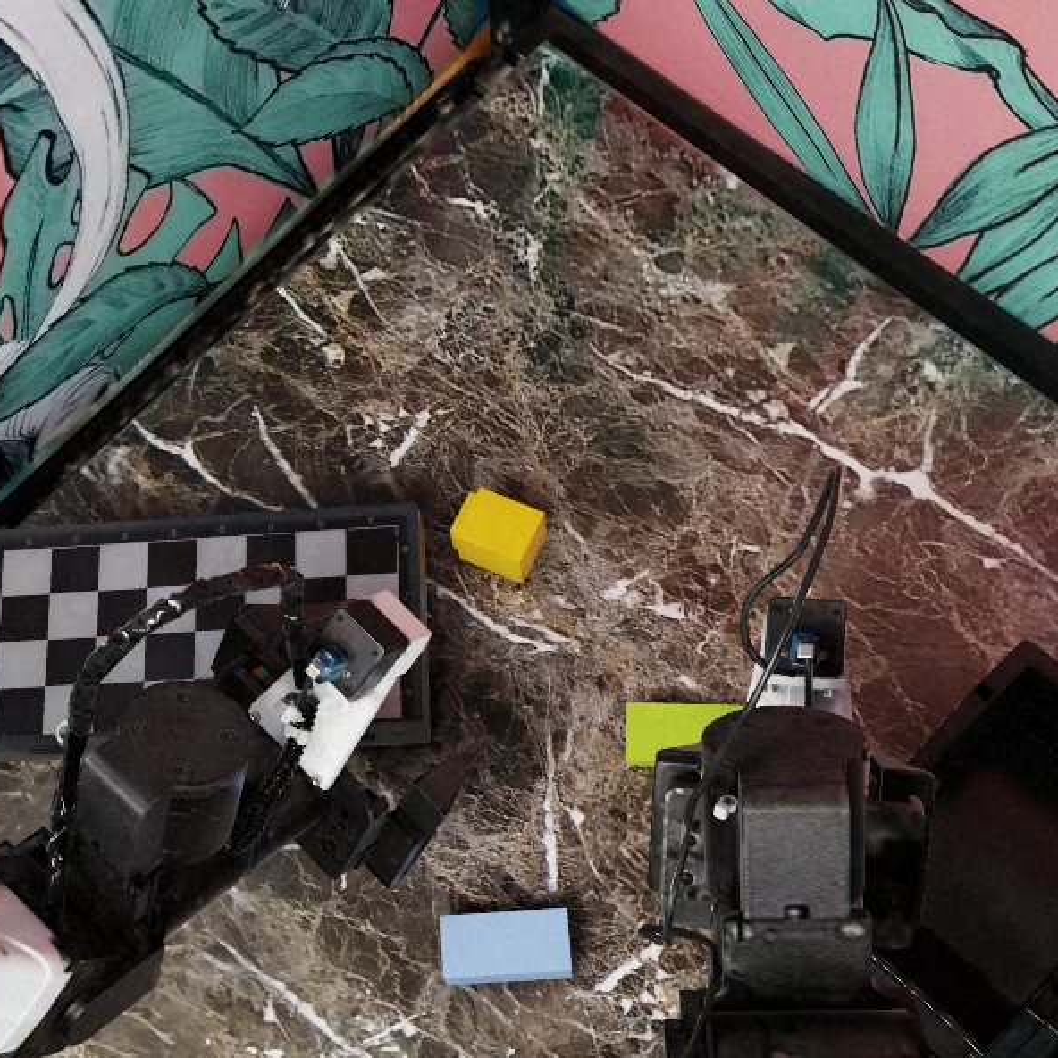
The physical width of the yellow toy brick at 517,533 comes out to 2 inches.
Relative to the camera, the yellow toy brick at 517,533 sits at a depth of 42 inches.
